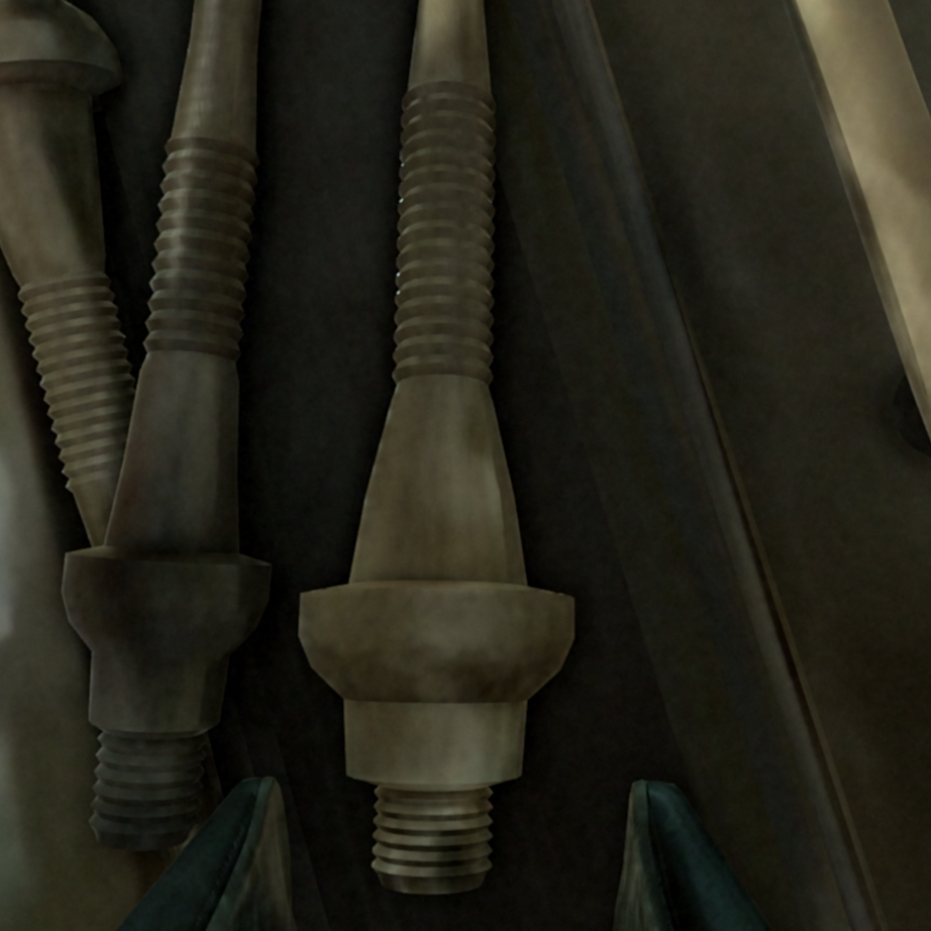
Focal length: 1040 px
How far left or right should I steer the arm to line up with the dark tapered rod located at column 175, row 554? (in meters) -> 0.03 m to the left.
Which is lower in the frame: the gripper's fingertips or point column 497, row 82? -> The gripper's fingertips.
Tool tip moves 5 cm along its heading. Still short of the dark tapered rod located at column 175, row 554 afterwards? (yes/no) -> No.
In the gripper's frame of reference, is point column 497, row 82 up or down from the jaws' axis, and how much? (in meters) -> 0.05 m up.
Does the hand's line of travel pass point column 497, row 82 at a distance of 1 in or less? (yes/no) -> No.
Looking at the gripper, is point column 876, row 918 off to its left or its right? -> Right.
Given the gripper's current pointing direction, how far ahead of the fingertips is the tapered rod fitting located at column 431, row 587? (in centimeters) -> 1 cm.
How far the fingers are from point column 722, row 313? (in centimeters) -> 7 cm.
